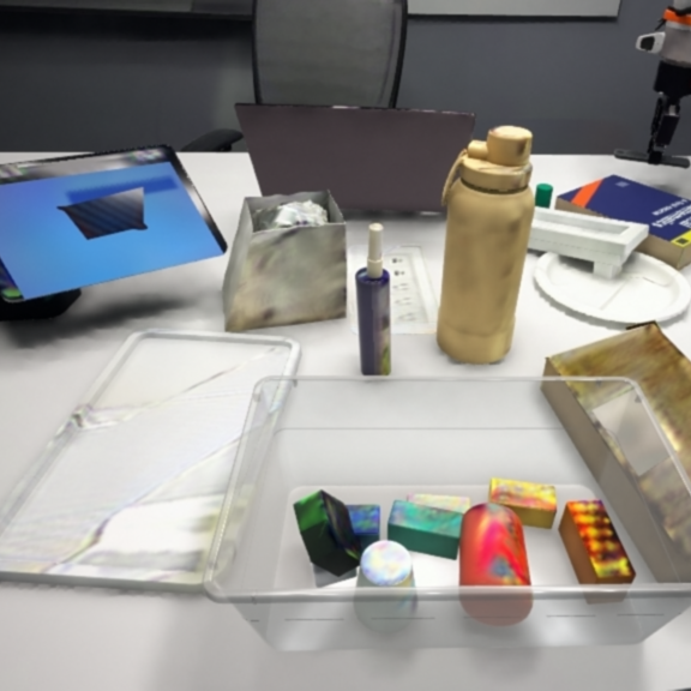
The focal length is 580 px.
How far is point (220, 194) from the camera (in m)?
1.087
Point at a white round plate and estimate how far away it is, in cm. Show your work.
Location: (662, 284)
Edges: (541, 288), (690, 286)
Span in pixels = √((690 − 541)² + (288 − 286)²) = 149 px
Real span ≈ 21.8 cm
Depth = focal length × real span ÷ span in pixels = 580 × 21.8 ÷ 149 = 84.9 cm
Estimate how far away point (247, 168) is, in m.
1.200
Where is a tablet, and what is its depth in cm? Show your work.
Location: (24, 256)
Edges: (73, 155), (89, 285)
Span in pixels = √((89 − 73)² + (285 − 155)²) = 131 px
Real span ≈ 15.8 cm
Depth = focal length × real span ÷ span in pixels = 580 × 15.8 ÷ 131 = 70.0 cm
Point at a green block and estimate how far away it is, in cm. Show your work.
Location: (413, 520)
Edges: (387, 522), (460, 537)
Span in pixels = √((460 − 387)² + (537 − 522)²) = 75 px
Real span ≈ 6.0 cm
Depth = focal length × real span ÷ span in pixels = 580 × 6.0 ÷ 75 = 46.4 cm
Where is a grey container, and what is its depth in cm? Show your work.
Location: (288, 281)
Edges: (278, 194), (289, 325)
Span in pixels = √((289 − 278)² + (325 − 194)²) = 131 px
Real span ≈ 17.0 cm
Depth = focal length × real span ÷ span in pixels = 580 × 17.0 ÷ 131 = 75.3 cm
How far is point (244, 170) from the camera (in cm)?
118.9
